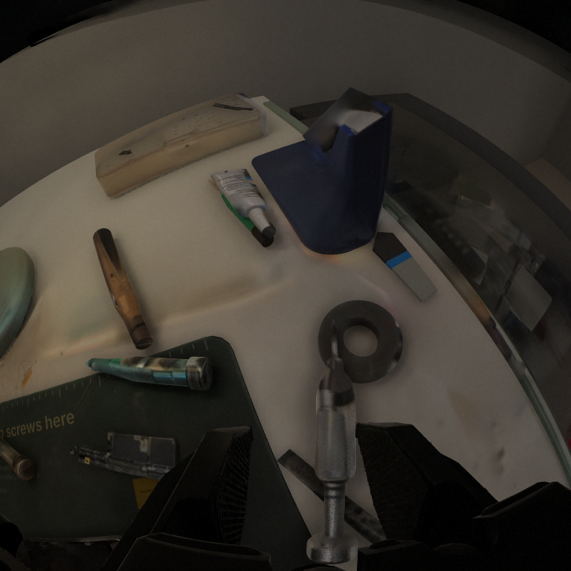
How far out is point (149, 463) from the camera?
0.12m

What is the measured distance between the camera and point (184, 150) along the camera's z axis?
0.25m

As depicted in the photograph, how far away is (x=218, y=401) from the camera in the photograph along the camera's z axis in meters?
0.14

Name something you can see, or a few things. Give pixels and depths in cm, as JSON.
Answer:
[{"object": "silver screwdriver", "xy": [337, 452], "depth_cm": 10.6}, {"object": "dark blue stand", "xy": [344, 195], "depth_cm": 22.1}, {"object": "multicolored screwdriver", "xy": [195, 377], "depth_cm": 12.9}, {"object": "phone logic board", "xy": [134, 461], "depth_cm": 11.5}, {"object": "translucent parts box", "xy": [177, 141], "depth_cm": 23.8}]

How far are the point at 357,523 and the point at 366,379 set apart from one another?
78 millimetres

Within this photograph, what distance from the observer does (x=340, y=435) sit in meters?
0.11

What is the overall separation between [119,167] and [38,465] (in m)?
0.27

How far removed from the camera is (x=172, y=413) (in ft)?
0.44

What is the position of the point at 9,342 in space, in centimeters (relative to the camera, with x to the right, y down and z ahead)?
(-23.7, 4.9, 15.1)

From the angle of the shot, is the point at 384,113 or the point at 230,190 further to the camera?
the point at 230,190

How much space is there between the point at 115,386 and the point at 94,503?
0.08 m

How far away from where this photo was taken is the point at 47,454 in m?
0.11

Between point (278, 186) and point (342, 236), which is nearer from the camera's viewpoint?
point (342, 236)

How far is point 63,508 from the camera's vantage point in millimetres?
94

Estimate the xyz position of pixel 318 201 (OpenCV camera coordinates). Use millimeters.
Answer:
(27, -68, 218)

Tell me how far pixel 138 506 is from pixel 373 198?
246mm

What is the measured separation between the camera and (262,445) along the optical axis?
0.413 feet
